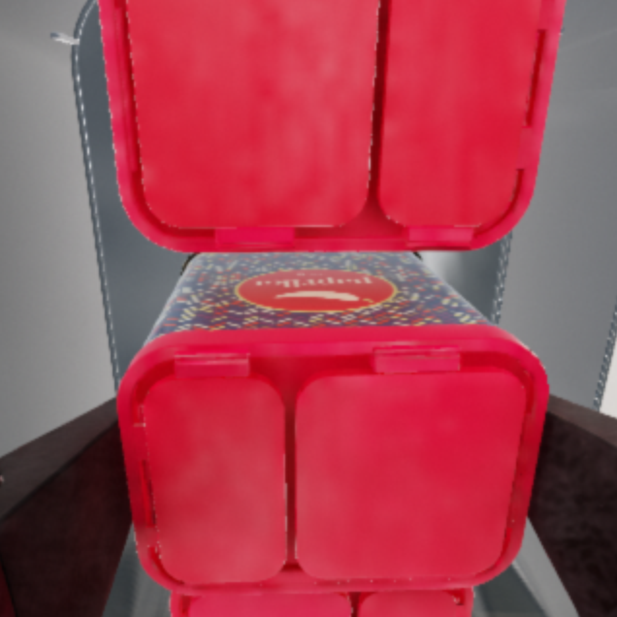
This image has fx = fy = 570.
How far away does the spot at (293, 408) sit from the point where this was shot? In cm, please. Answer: Close to 8.8 cm.
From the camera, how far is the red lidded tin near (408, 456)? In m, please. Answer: Around 0.087 m.
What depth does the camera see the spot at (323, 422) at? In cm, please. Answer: Maybe 8.5 cm.
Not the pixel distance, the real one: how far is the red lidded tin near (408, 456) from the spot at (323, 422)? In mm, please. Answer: About 15 mm.
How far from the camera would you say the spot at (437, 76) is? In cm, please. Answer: Estimated at 8.6 cm.
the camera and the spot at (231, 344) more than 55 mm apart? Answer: yes
